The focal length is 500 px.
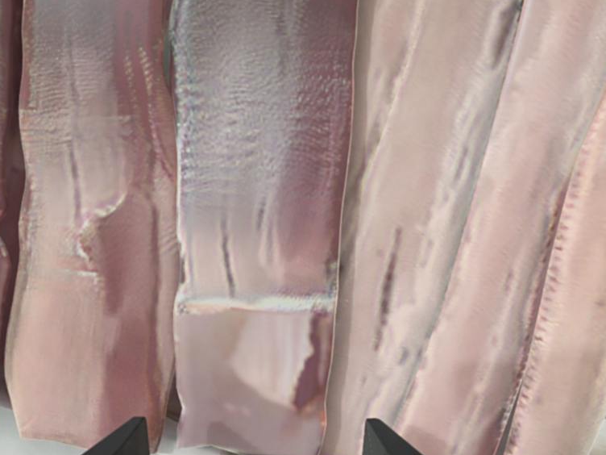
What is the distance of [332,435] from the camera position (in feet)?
0.485

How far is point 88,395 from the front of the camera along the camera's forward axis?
0.426 feet

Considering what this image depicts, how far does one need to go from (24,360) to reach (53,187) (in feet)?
0.156

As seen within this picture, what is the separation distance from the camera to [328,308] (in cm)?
13.2

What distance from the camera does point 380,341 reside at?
0.481ft

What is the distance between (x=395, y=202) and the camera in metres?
0.143

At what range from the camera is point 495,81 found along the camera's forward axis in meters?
0.142

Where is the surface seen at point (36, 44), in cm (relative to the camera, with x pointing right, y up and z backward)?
(-6.5, 4.4, -12.0)

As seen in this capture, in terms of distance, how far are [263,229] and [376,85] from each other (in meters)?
0.050

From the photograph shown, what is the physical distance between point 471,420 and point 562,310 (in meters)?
0.041

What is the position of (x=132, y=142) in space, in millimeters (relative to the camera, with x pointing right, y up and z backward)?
(-43, 22, -126)

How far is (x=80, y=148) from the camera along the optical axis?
12.5cm

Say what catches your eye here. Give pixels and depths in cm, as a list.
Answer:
- pink bacon strip (85,144): 12.5 cm

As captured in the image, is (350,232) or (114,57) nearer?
(114,57)

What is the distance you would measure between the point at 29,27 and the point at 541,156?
0.132 metres

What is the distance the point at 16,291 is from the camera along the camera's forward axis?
127 millimetres

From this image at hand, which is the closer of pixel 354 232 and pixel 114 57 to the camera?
pixel 114 57
